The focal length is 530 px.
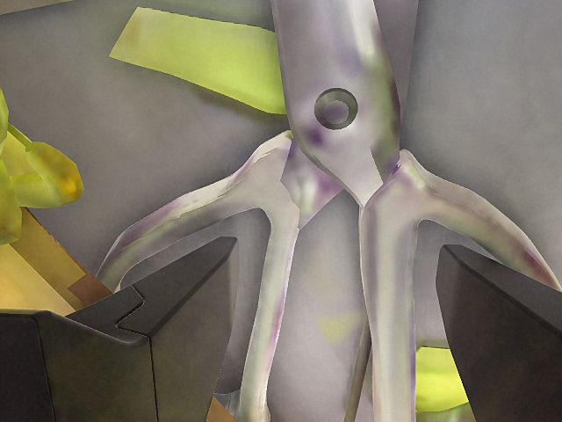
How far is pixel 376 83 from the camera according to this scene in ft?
0.292

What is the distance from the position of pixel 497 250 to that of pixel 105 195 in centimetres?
8.3

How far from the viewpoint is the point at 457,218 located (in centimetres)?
9.9

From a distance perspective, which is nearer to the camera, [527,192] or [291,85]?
[291,85]

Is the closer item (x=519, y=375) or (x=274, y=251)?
(x=519, y=375)

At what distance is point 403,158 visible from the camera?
0.318 ft

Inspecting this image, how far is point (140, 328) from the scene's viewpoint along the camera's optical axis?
0.221 ft

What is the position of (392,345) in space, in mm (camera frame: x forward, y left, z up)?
(116, -24, -29)

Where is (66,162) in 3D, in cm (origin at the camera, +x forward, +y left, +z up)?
(6.4, 2.6, 0.6)

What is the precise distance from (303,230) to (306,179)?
0.87 inches

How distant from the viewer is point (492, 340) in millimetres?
87

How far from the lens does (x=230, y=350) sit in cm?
14.3

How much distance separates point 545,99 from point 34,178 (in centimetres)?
9.1

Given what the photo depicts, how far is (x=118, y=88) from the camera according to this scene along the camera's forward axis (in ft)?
0.347

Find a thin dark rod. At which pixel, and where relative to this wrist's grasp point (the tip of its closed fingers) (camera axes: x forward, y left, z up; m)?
[351,416], offset (0.030, -0.007, -0.045)

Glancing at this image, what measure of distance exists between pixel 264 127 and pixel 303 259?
34 millimetres

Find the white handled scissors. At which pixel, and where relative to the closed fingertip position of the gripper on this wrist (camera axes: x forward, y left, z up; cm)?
(339, 120), offset (-2.6, 0.2, 2.7)

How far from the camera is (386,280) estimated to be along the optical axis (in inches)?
4.26

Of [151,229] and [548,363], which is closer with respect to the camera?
[548,363]
